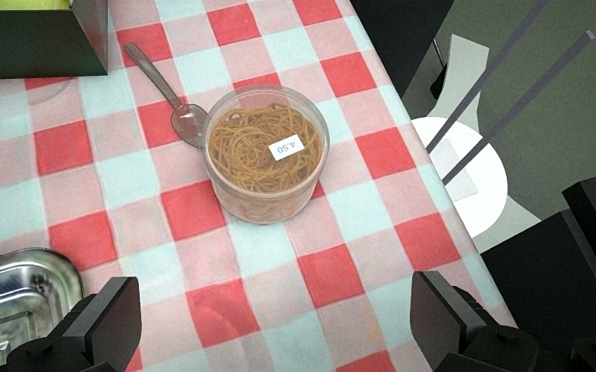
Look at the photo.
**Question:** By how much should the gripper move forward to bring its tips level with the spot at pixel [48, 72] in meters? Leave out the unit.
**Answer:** 0.255

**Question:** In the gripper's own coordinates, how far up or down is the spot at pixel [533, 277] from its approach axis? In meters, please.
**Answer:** down 0.109

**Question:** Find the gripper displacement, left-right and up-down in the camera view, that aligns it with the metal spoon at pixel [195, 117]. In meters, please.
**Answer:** left 0.063, then up 0.042

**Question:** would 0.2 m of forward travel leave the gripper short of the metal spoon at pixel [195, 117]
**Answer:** Yes.

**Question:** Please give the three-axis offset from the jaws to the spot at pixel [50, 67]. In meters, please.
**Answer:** left 0.176, then up 0.082, then forward 0.249

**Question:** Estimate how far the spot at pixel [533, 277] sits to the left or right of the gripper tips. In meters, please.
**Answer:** right 0.243

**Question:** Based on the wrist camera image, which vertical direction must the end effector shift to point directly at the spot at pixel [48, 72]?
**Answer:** up

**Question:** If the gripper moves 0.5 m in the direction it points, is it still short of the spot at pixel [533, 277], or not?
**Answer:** No.

